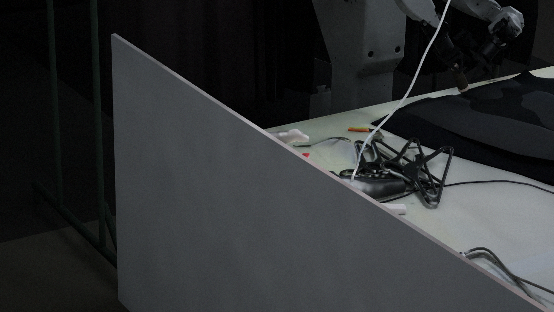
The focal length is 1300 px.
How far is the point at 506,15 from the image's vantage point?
15.146 ft

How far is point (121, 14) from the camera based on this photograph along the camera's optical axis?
5.279 metres

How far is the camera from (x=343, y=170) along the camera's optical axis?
13.502 ft

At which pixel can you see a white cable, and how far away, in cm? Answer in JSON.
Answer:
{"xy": [424, 54], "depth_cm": 383.6}

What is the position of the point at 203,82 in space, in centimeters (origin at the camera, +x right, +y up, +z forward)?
(-30.6, 30.6, 537.9)

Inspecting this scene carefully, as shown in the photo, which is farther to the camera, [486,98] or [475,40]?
[475,40]

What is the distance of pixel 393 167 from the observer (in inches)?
161.69

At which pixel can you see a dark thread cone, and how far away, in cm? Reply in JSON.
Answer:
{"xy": [461, 82], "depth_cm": 452.5}

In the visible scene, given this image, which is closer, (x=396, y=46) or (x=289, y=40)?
(x=396, y=46)

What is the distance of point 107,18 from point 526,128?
1933mm

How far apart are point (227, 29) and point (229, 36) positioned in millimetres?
33

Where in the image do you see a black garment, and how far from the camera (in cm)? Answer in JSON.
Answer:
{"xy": [472, 123], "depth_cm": 442.1}

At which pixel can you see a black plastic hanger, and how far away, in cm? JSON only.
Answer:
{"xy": [411, 169], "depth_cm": 407.6}

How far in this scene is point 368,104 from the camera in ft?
16.165

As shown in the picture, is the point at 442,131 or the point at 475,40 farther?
the point at 475,40

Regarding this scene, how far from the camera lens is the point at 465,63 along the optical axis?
5.577m

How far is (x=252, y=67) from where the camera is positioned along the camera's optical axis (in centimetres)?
550.3

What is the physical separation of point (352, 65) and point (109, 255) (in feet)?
3.971

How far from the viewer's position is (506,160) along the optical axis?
165.42 inches

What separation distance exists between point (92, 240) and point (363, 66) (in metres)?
1.315

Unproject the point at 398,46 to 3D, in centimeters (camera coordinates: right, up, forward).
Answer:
(45.5, 41.0, 486.7)
